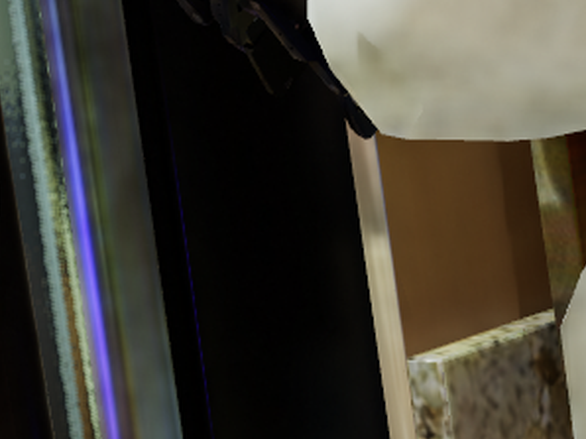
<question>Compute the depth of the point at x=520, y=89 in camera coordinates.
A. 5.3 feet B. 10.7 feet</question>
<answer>A.</answer>
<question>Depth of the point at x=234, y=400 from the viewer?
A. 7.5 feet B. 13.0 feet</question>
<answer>A.</answer>
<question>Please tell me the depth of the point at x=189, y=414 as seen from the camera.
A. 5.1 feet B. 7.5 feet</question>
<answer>B.</answer>
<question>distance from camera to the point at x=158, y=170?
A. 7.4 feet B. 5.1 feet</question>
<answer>A.</answer>
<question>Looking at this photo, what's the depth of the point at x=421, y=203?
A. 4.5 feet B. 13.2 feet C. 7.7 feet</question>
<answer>C.</answer>
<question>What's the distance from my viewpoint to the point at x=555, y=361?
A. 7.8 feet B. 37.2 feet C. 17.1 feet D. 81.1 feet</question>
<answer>A.</answer>
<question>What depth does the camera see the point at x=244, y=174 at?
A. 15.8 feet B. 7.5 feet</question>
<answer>B.</answer>
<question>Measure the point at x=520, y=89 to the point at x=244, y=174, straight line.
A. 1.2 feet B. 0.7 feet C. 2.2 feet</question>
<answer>C.</answer>
